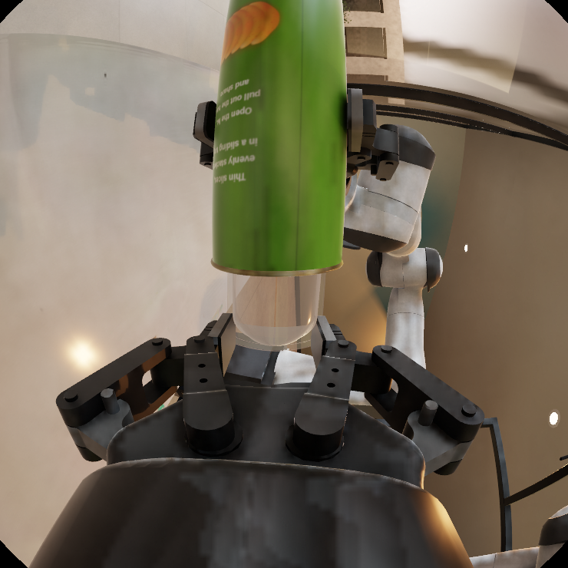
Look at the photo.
further back: the point at column 67, row 86 or the point at column 171, row 273: the point at column 171, row 273
further back: the point at column 150, row 117 or the point at column 348, row 121: the point at column 150, row 117
further back: the green chips container located at column 276, row 128 or the point at column 388, row 90: the point at column 388, row 90
the point at column 243, row 105 distance from the green chips container located at column 276, row 128: 1.9 centimetres
the point at column 316, row 391 depth: 7.1 centimetres
viewer distance to the point at column 243, row 105: 9.0 centimetres
real distance the point at column 388, row 90 to the point at column 171, row 273: 126.8 centimetres
